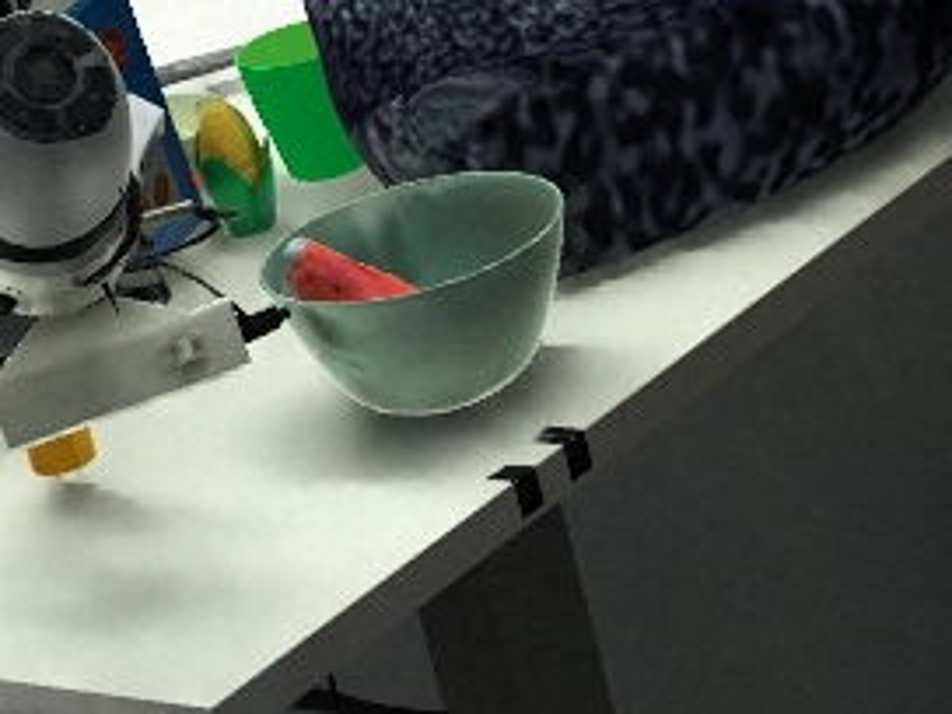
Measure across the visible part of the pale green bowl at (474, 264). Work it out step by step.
Physical span ~ 15.0 cm
Edges: (266, 292), (552, 292)
Apparent span = 552 - 266 = 286 px
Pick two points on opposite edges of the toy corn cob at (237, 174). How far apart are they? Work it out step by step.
Physical span ~ 8.2 cm
Edges: (221, 101), (251, 237)
Apparent span = sqrt((251 - 221)**2 + (237 - 101)**2) = 139 px
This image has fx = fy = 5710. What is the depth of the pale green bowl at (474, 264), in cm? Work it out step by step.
Depth = focal length * physical span / apparent span = 5710 * 15.0 / 286 = 299.5 cm
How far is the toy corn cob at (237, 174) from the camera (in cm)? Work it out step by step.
Depth = focal length * physical span / apparent span = 5710 * 8.2 / 139 = 336.8 cm
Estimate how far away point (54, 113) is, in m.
2.733
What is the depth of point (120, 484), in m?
3.066
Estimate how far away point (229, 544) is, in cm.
295.3
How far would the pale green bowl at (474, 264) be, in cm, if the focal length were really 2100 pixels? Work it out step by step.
Depth = focal length * physical span / apparent span = 2100 * 15.0 / 286 = 110.1 cm
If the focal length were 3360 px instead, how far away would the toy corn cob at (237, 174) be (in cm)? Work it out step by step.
Depth = focal length * physical span / apparent span = 3360 * 8.2 / 139 = 198.2 cm
